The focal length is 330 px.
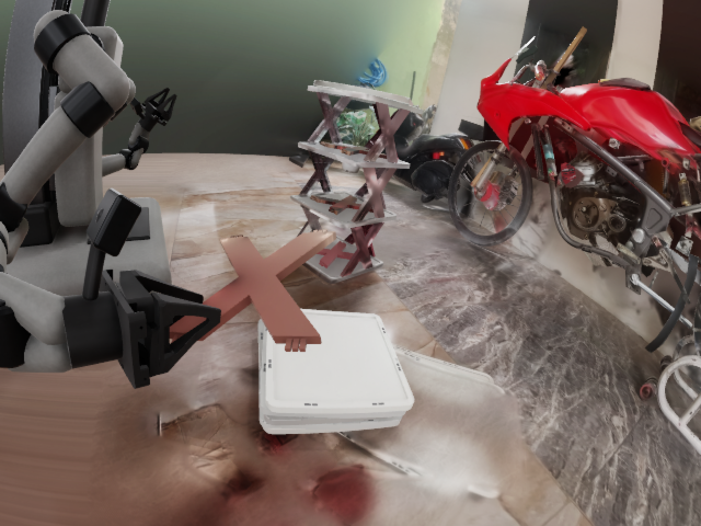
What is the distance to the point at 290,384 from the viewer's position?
0.535 m

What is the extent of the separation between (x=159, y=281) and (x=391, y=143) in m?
0.799

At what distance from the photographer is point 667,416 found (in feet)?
2.049

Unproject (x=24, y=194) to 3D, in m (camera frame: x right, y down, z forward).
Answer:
(-0.498, -0.105, 0.320)

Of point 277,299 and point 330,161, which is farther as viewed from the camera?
point 330,161

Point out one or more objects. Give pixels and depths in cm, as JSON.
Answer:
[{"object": "assembled shelf rack", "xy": [358, 219], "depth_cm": 96.4}, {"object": "red motorcycle", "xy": [612, 221], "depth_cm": 94.7}]

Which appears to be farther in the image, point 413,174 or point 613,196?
point 413,174

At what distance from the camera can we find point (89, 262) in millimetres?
190

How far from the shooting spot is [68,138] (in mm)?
349

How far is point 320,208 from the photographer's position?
1017 millimetres

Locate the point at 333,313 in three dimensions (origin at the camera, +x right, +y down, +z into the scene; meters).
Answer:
(-0.039, 0.116, 0.744)

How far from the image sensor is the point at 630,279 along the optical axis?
2.747 feet

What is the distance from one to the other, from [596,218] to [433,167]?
1.138 metres

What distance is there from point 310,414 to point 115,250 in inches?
16.48

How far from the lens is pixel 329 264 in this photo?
107.0cm

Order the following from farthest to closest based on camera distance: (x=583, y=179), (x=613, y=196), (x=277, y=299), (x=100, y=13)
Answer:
(x=583, y=179) → (x=613, y=196) → (x=100, y=13) → (x=277, y=299)

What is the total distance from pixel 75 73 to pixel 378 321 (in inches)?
30.74

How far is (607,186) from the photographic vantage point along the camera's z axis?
97.1 cm
